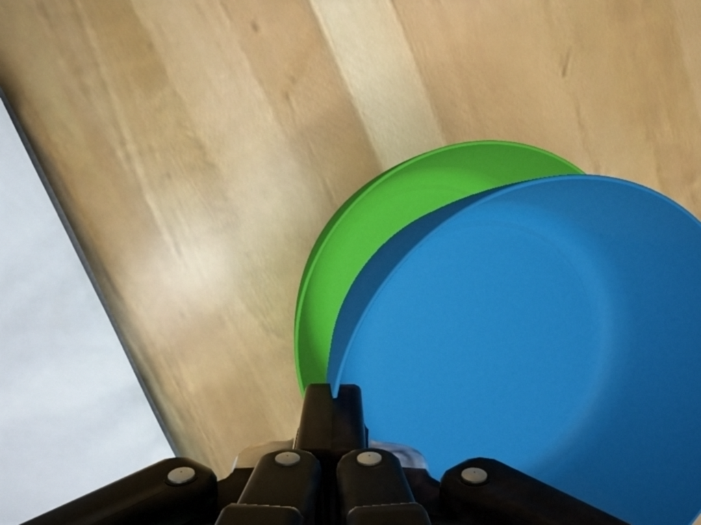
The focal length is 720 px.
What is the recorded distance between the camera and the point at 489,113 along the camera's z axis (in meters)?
0.267

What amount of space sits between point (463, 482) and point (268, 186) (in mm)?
150

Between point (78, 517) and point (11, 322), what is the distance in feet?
0.432

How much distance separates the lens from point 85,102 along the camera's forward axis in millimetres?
229

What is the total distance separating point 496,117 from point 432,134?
26 millimetres

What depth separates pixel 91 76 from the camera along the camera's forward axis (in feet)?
0.748

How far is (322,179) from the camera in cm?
25.5

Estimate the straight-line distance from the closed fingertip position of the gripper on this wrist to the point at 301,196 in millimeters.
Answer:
101

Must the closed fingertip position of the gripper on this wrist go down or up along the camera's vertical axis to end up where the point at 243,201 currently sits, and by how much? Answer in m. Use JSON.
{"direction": "up", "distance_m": 0.060}

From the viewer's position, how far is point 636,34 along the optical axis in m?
0.276

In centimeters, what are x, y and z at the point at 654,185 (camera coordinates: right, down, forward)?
(12.3, -3.1, 29.3)

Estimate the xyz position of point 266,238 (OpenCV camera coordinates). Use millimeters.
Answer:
(-30, -9, 254)

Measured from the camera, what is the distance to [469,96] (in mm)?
263

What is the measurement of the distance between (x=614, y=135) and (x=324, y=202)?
11.9cm

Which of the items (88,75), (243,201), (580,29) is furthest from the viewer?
(580,29)

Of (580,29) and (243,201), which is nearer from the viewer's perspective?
(243,201)

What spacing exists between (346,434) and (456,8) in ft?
0.559

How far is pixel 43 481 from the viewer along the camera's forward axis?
24.2 cm

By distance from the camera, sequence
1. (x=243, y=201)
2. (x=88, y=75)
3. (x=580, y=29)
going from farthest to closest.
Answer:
(x=580, y=29) > (x=243, y=201) > (x=88, y=75)

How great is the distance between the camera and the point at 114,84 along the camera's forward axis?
230 millimetres

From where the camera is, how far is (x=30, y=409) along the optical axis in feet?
0.770

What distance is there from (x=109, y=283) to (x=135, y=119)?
5.5 cm

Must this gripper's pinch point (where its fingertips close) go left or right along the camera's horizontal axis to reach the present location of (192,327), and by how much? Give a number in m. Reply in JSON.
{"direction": "left", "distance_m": 0.052}

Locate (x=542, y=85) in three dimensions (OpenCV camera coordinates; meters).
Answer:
(0.072, -0.066, 0.270)

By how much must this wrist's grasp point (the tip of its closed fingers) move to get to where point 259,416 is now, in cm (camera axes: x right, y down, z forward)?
(-3.0, 1.9, 9.1)

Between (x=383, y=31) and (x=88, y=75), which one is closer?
(x=88, y=75)
